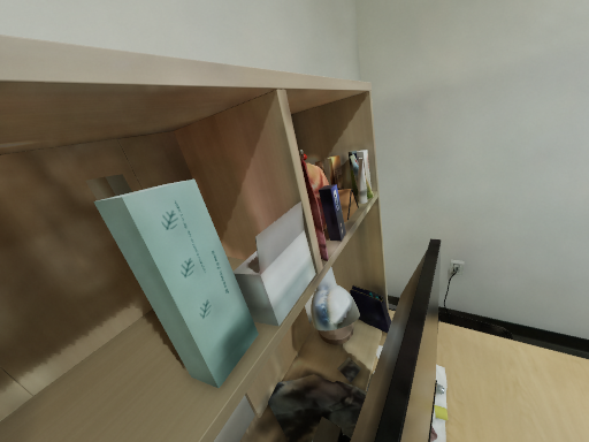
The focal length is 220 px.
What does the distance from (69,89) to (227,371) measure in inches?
10.02

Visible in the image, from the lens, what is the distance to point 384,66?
110.8 centimetres

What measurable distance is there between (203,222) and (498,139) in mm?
1372

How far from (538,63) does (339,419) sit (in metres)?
1.436

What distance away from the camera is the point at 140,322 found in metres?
0.332

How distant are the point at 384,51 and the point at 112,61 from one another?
134.5cm

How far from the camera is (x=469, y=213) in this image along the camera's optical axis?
3.926ft

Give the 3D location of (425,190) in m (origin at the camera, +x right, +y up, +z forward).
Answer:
(0.764, 0.178, 1.263)

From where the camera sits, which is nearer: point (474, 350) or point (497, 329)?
point (474, 350)

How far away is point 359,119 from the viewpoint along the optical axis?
1.869ft

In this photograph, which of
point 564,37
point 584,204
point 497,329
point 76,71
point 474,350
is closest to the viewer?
point 76,71

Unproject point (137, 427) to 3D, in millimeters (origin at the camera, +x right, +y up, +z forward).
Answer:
(-144, -190, 198)

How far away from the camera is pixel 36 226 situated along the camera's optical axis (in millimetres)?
252

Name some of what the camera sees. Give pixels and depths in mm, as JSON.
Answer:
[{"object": "white box", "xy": [262, 288], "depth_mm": 245}, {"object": "teal box", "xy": [175, 218], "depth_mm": 177}, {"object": "dark blue box", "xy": [339, 230], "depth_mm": 410}]

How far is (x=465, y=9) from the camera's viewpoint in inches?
35.09

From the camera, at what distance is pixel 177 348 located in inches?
8.43

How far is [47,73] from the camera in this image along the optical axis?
0.338 ft

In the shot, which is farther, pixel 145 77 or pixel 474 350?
pixel 474 350
